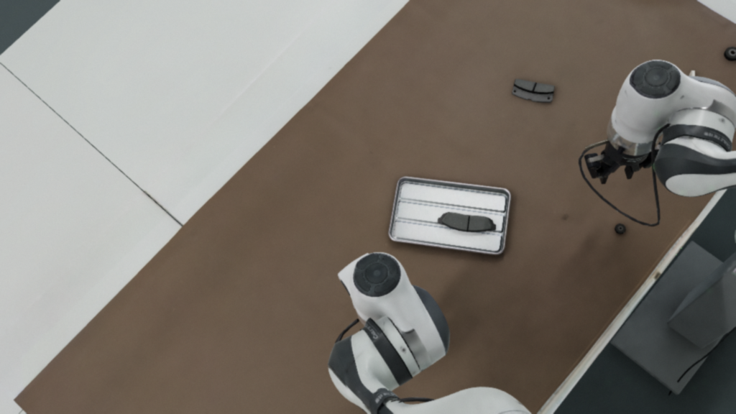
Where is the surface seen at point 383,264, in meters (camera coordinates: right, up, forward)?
(0.022, -0.081, 1.077)

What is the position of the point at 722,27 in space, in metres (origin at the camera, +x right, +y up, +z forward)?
(0.783, 0.396, 1.677)

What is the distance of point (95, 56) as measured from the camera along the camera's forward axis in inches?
70.85

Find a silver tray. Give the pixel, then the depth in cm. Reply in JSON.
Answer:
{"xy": [420, 208], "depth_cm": 158.2}

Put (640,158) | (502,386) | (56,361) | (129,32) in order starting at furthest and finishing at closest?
(129,32)
(56,361)
(502,386)
(640,158)

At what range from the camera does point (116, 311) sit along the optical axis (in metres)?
1.57

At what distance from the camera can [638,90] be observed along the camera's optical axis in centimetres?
113.4

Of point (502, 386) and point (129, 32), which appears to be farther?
point (129, 32)

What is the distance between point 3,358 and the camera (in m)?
1.56

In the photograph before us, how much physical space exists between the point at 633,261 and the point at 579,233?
117 millimetres

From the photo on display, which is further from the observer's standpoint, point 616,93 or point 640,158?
point 616,93

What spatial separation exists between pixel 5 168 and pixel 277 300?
2.341 ft

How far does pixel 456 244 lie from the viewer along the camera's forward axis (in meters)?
1.55

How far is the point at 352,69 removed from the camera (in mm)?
1719

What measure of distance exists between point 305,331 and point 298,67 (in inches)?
24.06

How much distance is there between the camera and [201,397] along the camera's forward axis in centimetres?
149.0

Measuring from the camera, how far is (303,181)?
163.5cm

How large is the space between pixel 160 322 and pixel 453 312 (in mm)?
596
